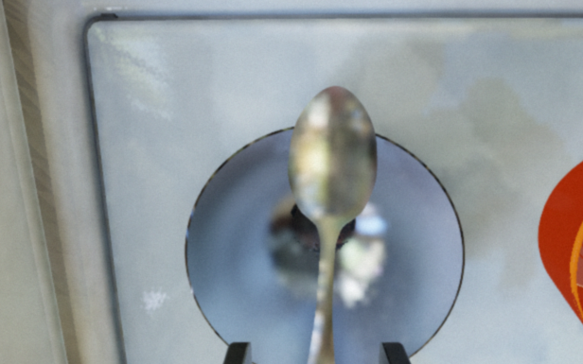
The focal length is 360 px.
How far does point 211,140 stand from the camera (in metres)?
0.21

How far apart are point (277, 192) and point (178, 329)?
0.12 metres

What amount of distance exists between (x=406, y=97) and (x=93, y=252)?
0.21 m

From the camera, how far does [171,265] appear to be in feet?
0.76

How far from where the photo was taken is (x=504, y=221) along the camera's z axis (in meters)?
0.21

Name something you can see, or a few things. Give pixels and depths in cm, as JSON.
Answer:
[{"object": "silver spoon", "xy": [338, 130], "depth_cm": 13.6}]

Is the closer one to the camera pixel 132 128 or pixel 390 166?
pixel 390 166

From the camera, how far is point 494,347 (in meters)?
0.22

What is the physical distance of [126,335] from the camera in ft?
0.82

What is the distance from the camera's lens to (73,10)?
7.91 inches

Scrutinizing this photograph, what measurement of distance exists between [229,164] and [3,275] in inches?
5.58

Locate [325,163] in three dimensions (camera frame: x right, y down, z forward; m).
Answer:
(0.013, -0.007, 0.136)

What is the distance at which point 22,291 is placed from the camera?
20.3 cm

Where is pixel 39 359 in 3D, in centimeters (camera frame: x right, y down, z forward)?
(-14.7, 10.4, 21.5)

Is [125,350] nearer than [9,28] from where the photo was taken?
No

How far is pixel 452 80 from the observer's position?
0.19 meters

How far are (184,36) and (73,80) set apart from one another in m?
0.07
